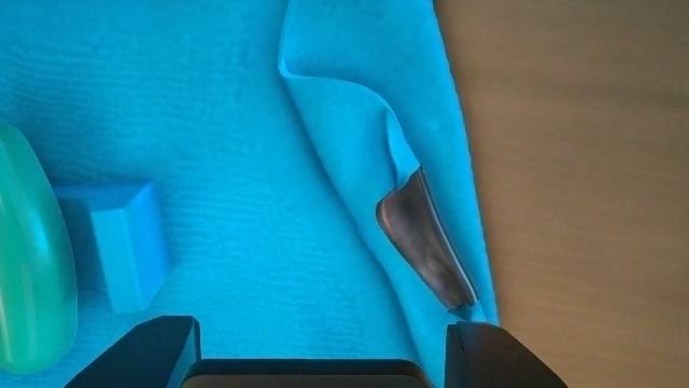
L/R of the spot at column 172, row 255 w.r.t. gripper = left
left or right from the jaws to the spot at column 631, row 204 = right
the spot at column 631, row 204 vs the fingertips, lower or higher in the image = higher
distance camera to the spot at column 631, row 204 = 7.8 in
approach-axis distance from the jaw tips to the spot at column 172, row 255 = 2.3 in
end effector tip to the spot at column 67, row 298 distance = 3.2 in
